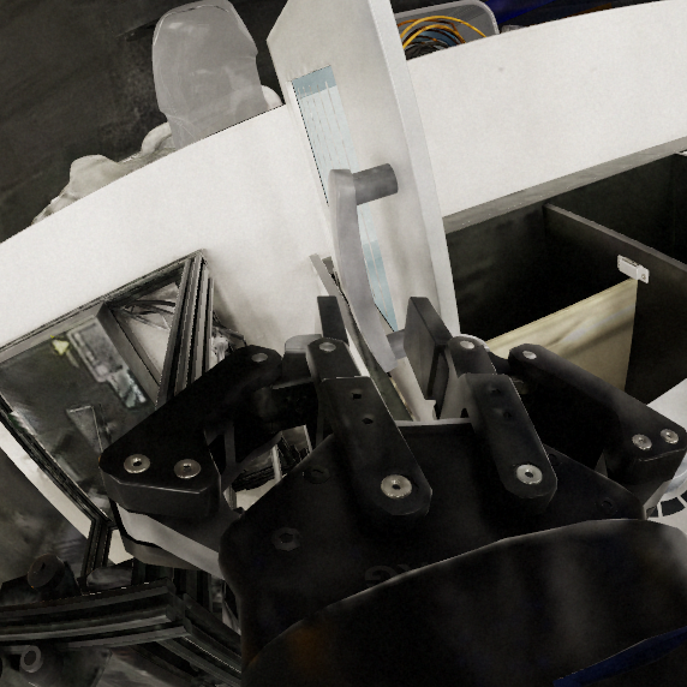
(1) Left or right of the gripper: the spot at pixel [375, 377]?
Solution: Right
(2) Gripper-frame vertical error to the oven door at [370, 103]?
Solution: Up 79 millimetres
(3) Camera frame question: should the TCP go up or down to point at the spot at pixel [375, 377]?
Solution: Down
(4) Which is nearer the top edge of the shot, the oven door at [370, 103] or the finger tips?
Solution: The oven door at [370, 103]
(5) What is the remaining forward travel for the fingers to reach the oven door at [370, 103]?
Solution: 36 millimetres
